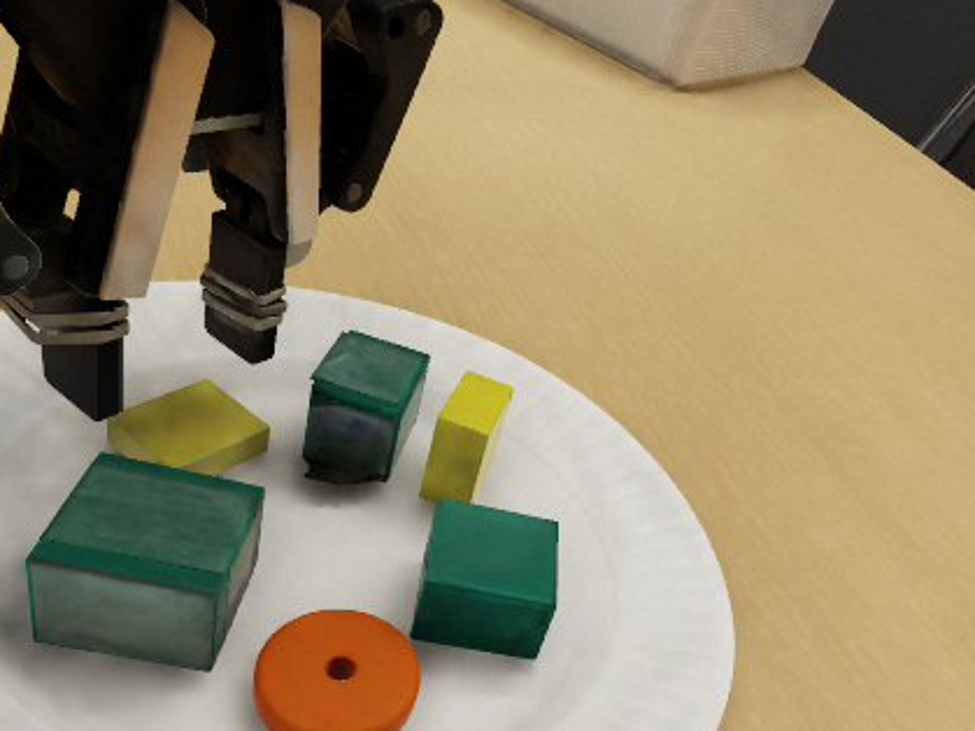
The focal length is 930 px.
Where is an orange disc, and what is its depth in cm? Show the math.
Position in the image: (371, 704)
Edge pixels: (253, 683), (420, 683)
Apparent size = 420 - 253 = 167 px
Physical size ≈ 3.7 cm
Distance = focal length × physical size / apparent size = 930 × 3.7 / 167 = 20.6 cm
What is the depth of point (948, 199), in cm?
72.1
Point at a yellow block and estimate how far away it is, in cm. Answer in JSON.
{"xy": [468, 413], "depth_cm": 26.8}
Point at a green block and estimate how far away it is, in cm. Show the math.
Position in the image: (147, 580)
Edge pixels: (37, 540), (248, 582)
Apparent size = √((248 - 37)² + (582 - 540)²) = 215 px
Physical size ≈ 4.6 cm
Distance = focal length × physical size / apparent size = 930 × 4.6 / 215 = 19.9 cm
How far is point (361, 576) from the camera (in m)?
0.253
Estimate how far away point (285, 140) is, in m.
0.217
